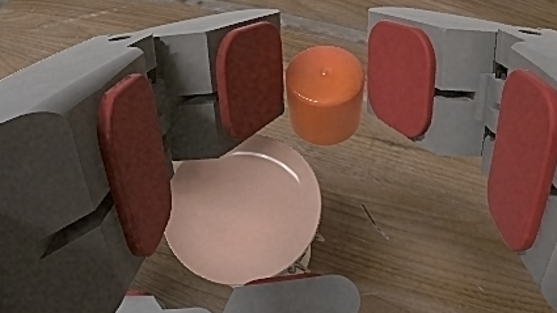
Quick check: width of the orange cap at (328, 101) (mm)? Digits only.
25
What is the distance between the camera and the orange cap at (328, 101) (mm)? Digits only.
130
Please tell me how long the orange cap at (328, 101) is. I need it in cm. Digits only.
3.5
